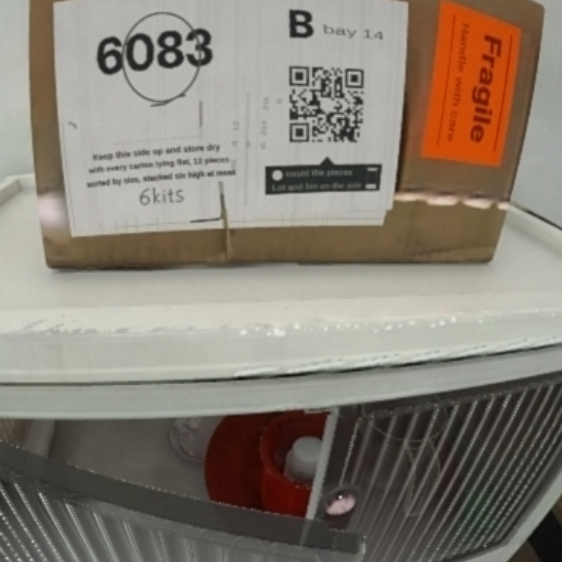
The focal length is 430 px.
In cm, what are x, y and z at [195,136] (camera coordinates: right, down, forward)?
(-3.6, -6.2, 17.4)

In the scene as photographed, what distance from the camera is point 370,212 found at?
0.208 m

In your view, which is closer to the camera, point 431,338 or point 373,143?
point 431,338

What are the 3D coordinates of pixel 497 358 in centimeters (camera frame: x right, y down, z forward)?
(9.5, 3.3, 17.1)

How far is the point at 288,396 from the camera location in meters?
0.153

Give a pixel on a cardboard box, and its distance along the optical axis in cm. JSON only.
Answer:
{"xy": [427, 69], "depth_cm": 18.3}

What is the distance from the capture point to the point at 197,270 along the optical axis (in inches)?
8.10

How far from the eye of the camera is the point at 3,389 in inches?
5.00

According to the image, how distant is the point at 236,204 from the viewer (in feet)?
0.629

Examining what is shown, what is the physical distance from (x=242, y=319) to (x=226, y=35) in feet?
0.380

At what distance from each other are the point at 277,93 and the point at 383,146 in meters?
0.056

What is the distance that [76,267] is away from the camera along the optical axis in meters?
0.190

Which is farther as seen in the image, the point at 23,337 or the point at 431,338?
the point at 431,338

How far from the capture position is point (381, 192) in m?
0.205

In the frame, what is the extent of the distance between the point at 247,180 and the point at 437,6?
0.127 m

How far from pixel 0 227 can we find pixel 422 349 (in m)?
0.272

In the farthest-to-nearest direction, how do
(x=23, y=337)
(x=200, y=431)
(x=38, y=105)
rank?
1. (x=200, y=431)
2. (x=38, y=105)
3. (x=23, y=337)

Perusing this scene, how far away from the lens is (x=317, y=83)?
0.575 feet
